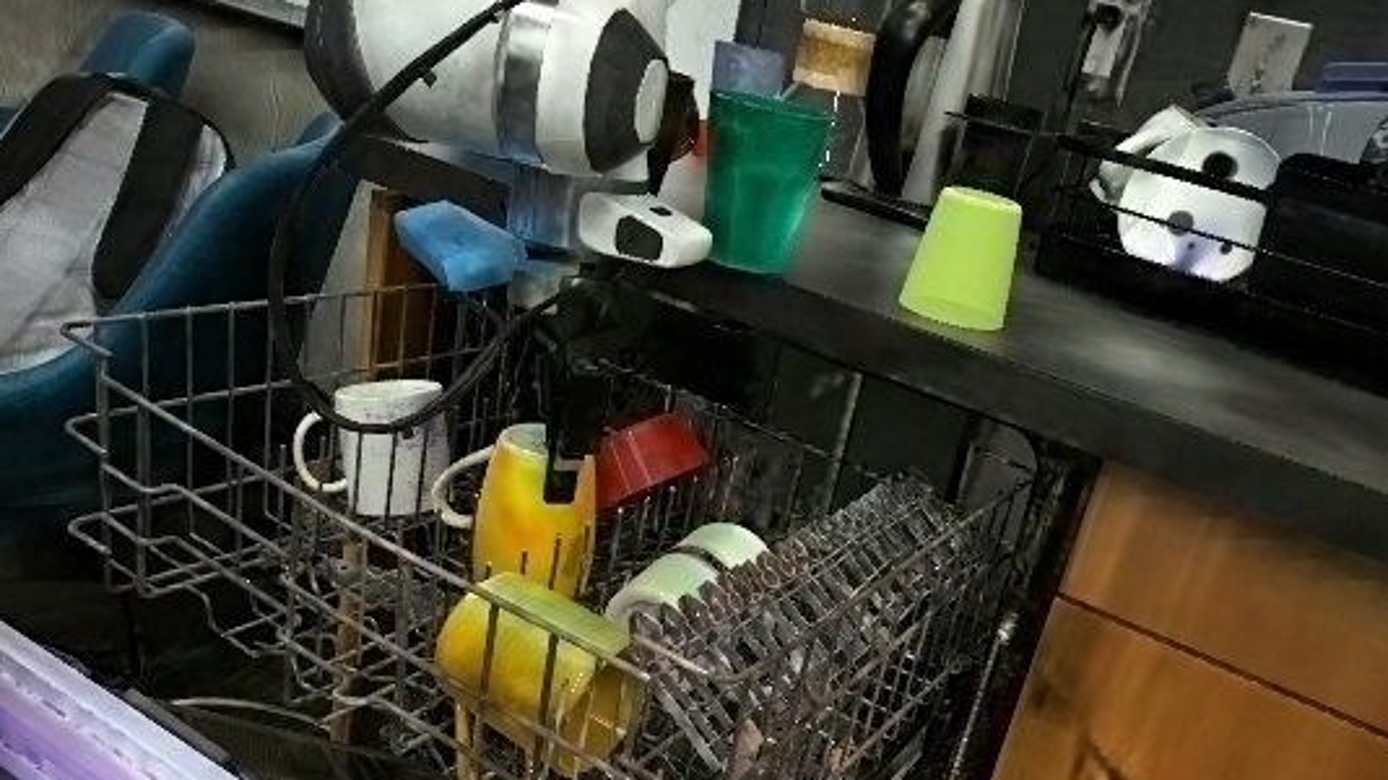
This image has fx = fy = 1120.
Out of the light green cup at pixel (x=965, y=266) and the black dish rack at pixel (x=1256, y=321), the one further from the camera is the black dish rack.
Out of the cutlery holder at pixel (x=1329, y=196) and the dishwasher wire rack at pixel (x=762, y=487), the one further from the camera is the dishwasher wire rack.
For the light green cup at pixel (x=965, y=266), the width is 66 mm.
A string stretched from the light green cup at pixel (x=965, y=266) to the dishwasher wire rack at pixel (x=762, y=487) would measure 301 mm.
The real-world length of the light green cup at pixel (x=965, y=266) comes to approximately 95 mm.
